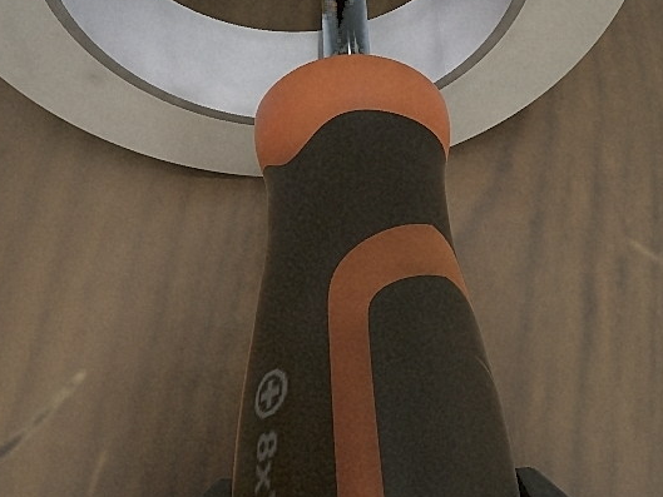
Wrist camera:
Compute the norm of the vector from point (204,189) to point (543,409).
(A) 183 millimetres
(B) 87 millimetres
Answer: (B)
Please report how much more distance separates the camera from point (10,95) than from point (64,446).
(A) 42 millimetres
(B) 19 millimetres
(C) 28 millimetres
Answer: (A)
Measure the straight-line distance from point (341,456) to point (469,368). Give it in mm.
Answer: 20 millimetres
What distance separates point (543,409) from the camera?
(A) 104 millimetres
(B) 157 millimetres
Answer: (B)
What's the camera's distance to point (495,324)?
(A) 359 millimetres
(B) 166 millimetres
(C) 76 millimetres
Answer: (B)
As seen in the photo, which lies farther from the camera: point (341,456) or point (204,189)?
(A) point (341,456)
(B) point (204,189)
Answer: (B)
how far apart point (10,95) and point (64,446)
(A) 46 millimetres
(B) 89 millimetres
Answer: (B)
